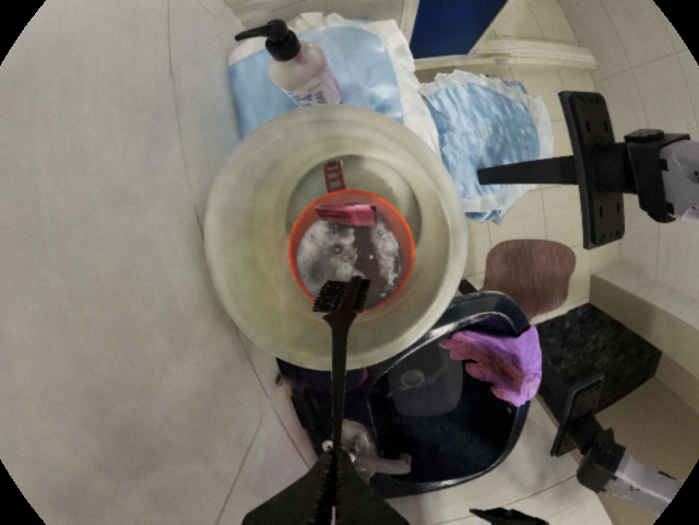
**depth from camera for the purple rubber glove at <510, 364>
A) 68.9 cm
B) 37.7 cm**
B) 37.7 cm

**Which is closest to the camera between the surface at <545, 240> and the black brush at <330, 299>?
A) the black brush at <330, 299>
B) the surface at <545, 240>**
A) the black brush at <330, 299>

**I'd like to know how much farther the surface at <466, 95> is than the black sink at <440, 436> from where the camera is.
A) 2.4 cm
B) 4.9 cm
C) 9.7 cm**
C) 9.7 cm

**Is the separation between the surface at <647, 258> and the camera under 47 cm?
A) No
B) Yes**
A) No

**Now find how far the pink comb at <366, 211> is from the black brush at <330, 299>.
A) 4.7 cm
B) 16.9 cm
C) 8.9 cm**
C) 8.9 cm

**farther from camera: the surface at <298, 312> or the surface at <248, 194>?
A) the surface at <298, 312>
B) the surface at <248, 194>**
A) the surface at <298, 312>

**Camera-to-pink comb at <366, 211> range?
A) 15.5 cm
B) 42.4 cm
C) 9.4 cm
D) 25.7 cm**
D) 25.7 cm

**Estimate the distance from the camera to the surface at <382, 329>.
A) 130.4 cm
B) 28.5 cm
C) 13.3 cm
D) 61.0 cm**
B) 28.5 cm

